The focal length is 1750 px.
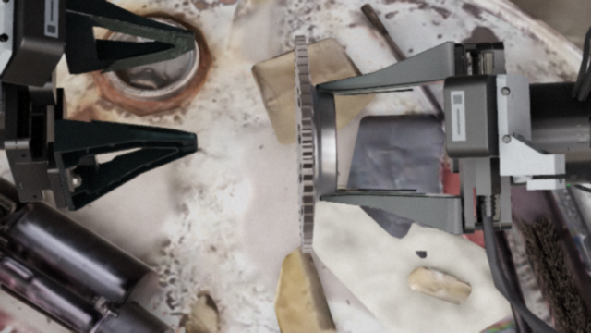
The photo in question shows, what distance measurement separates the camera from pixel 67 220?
3.646ft

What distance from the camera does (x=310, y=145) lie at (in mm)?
911

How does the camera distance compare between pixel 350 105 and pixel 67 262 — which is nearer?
pixel 67 262

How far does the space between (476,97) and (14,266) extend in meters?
0.345

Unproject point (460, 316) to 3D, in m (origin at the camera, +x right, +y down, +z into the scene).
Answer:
(0.105, 0.096, 1.114)

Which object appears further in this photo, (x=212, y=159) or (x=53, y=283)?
(x=212, y=159)

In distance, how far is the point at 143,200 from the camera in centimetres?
116.2

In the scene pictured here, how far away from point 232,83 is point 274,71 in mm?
30

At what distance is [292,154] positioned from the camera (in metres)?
1.179

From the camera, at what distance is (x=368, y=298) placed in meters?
1.118

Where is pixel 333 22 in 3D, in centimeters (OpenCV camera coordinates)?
(2.7, -10.1, 123.3)

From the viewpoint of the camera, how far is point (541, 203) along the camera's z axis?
3.750 feet

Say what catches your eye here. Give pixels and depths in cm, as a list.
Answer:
- round grey metal cap [152, 97]: 119.4 cm
- small beige block [448, 287]: 111.6 cm
- toothed metal gear [310, 187]: 91.9 cm
- dark metal rod [369, 12]: 122.8 cm

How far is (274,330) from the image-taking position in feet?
3.651

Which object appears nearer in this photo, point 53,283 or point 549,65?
point 53,283

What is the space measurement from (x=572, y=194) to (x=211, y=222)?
0.238m

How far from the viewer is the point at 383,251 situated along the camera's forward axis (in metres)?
1.135

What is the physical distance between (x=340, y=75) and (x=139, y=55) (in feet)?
0.750
